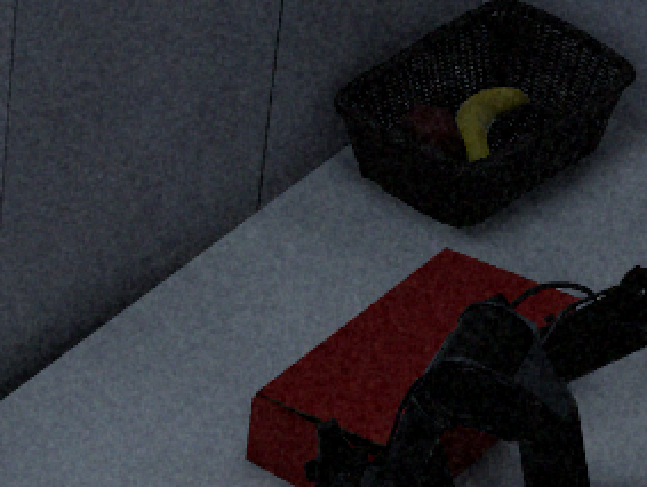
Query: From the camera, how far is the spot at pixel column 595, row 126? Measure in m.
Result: 4.44 metres
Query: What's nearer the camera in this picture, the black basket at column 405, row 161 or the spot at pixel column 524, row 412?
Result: the spot at pixel column 524, row 412
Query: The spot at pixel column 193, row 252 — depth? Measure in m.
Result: 4.28 metres
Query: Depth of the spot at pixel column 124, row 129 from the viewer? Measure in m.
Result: 4.08 metres
